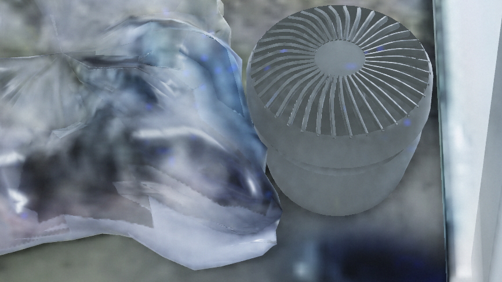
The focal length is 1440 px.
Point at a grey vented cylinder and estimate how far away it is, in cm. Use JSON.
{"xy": [368, 69], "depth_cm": 86.3}
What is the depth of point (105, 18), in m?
0.924
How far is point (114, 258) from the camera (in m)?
0.887
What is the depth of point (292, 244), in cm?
89.3
